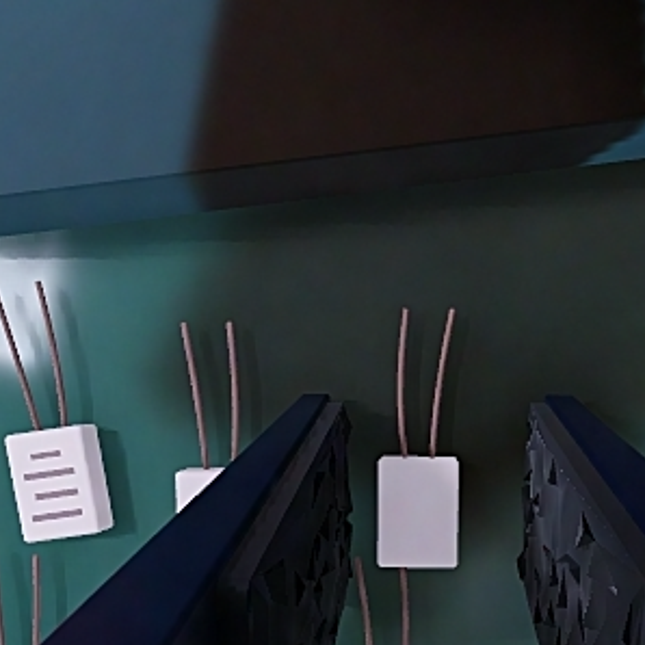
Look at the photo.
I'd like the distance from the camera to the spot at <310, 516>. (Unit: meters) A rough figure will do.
around 0.06 meters
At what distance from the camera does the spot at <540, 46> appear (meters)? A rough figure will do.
around 0.08 meters
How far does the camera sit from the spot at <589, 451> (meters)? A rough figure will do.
around 0.06 meters
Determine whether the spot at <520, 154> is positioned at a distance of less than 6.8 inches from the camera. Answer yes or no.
yes
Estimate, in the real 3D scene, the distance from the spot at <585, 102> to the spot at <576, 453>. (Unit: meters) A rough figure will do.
around 0.04 meters
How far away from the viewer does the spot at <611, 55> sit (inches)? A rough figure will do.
around 3 inches
